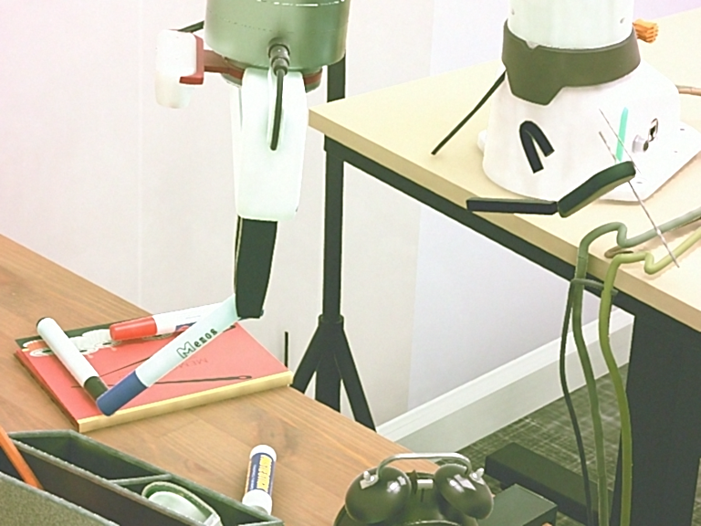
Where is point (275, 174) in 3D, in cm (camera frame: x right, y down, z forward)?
(-4.4, -5.1, 124.9)

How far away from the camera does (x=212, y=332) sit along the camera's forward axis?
1384 millimetres

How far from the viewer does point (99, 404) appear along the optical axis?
4.596ft

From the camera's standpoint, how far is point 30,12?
2.220 metres

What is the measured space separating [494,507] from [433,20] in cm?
129.6

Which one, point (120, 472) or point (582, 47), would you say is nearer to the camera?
point (120, 472)

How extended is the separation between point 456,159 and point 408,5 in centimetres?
69.9

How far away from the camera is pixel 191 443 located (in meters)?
1.581

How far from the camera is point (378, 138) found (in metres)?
2.035

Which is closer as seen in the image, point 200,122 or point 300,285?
point 200,122

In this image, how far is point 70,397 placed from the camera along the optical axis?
161.2 cm

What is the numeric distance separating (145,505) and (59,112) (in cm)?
104.5

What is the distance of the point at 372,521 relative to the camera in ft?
4.335

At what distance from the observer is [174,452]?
1.568 m

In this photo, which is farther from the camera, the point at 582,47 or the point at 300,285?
the point at 300,285

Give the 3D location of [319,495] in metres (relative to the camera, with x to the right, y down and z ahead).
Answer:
(-0.022, 0.165, 1.525)

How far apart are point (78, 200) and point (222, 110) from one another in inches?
8.65
